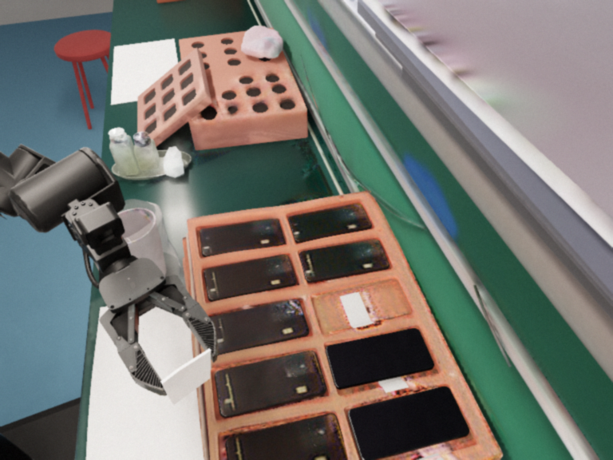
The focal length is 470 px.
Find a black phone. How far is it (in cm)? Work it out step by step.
Pixel: (371, 427)
Opposite edges: (353, 437), (459, 409)
Apparent size = √((459 - 353)² + (437 - 409)²) = 110 px
Actual size ≈ 16.1 cm
Distance = focal length × actual size / apparent size = 470 × 16.1 / 110 = 68.8 cm
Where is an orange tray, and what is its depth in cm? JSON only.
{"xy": [382, 299], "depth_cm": 83.1}
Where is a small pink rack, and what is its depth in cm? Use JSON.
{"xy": [169, 103], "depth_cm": 132.7}
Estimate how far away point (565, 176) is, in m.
0.252
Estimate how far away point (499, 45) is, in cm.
37.4
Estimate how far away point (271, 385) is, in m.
0.704
